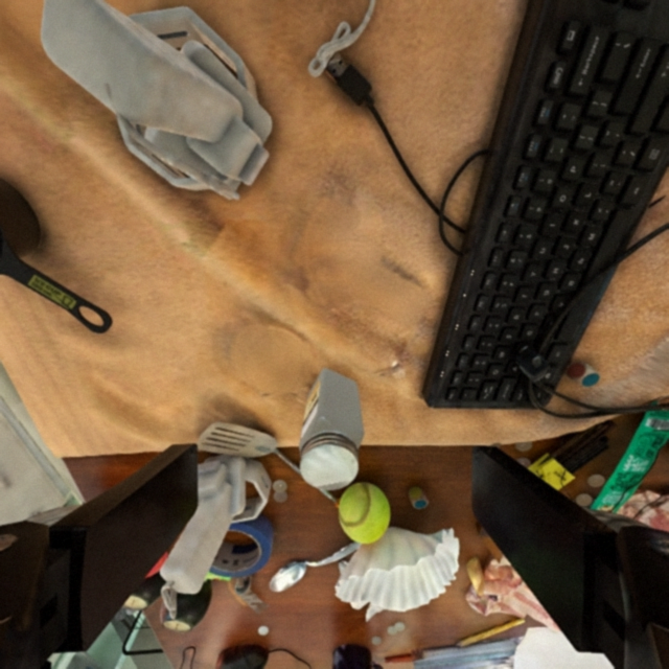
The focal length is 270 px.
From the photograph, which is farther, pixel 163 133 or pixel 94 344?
pixel 94 344

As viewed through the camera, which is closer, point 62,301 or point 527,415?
point 62,301

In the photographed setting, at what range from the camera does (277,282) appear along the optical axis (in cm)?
24.0

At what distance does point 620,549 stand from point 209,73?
0.778ft

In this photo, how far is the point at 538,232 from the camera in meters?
0.214

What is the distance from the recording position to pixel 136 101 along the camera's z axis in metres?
0.102

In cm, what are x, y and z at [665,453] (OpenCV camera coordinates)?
(41.9, 15.0, 34.2)

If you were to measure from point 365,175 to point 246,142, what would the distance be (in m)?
0.093

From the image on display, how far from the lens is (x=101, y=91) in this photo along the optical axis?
10.1 cm

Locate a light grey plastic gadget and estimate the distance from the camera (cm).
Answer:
[214,489], 29.1 cm

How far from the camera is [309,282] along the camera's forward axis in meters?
0.245

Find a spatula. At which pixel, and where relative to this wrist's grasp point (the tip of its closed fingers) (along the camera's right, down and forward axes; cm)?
[269, 444], offset (-7.7, 8.6, 22.2)

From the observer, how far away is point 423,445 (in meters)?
0.336

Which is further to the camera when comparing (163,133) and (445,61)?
(445,61)

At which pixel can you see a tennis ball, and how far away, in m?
(373, 508), 0.313 m

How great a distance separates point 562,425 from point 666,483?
22.9 centimetres

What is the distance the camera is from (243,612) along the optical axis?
498mm

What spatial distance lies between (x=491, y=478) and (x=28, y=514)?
6.423 feet

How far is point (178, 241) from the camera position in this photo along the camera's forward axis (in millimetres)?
230

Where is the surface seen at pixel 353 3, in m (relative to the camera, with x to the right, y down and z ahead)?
(0.013, -0.215, 0.176)
